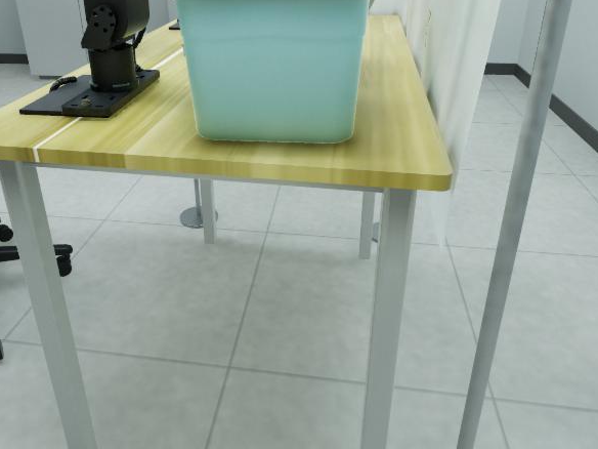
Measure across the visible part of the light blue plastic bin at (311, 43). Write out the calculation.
Physical span ≈ 18.7 cm
Edge pixels: (185, 55), (362, 54)
Apparent span = √((362 − 185)² + (55 − 54)²) = 177 px
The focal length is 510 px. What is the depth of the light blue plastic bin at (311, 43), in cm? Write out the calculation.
Distance = focal length × physical span / apparent span = 510 × 18.7 / 177 = 53.9 cm
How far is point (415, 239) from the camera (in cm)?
170.6
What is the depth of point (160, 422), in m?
1.091
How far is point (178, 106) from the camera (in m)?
0.709
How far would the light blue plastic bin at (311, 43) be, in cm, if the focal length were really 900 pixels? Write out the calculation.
Distance = focal length × physical span / apparent span = 900 × 18.7 / 177 = 95.1 cm
